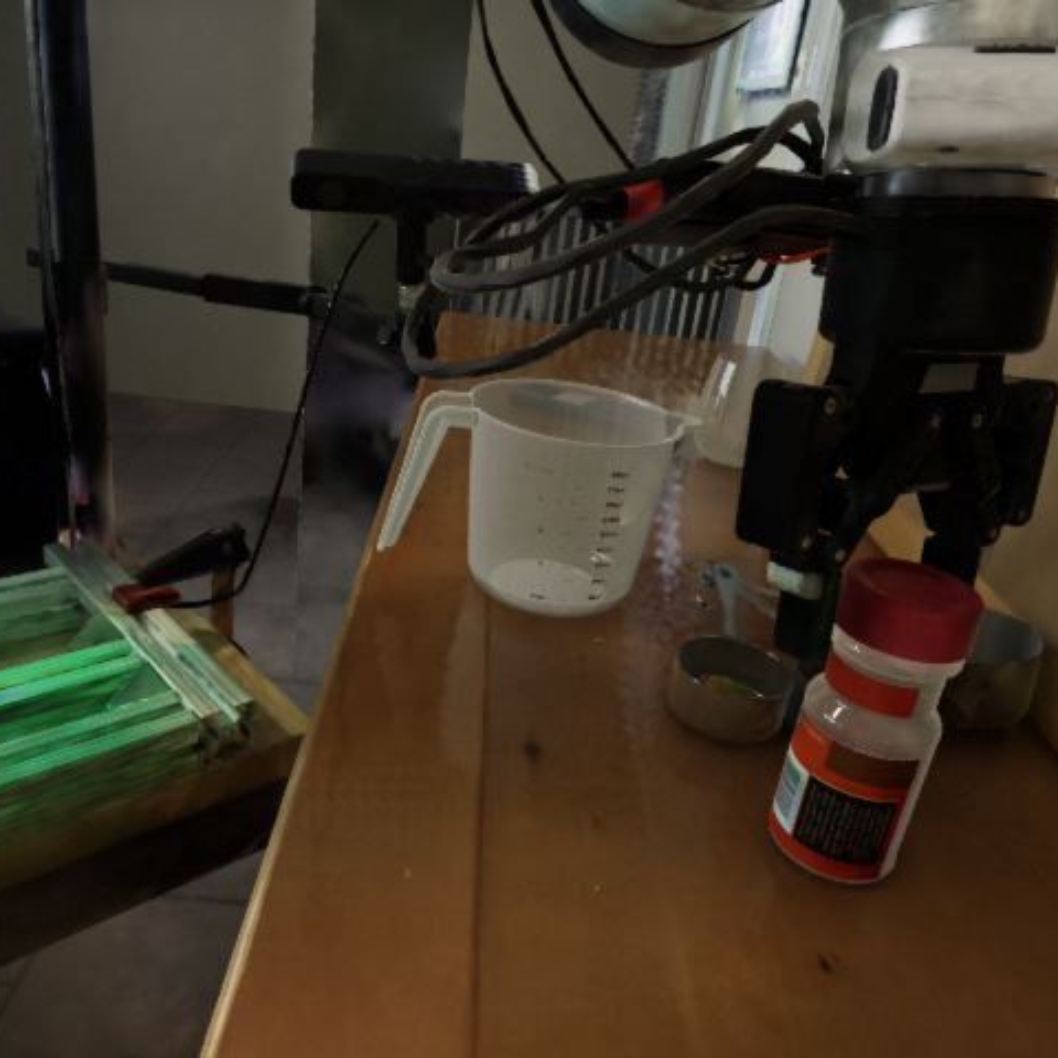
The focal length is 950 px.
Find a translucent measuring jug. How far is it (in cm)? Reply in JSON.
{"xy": [549, 477], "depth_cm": 53.0}
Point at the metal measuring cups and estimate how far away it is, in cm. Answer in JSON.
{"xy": [719, 708], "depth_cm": 47.5}
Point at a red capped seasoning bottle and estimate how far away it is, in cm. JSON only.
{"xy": [838, 803], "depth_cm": 38.2}
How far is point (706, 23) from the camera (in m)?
0.338
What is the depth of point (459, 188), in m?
0.665
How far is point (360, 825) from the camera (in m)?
0.399
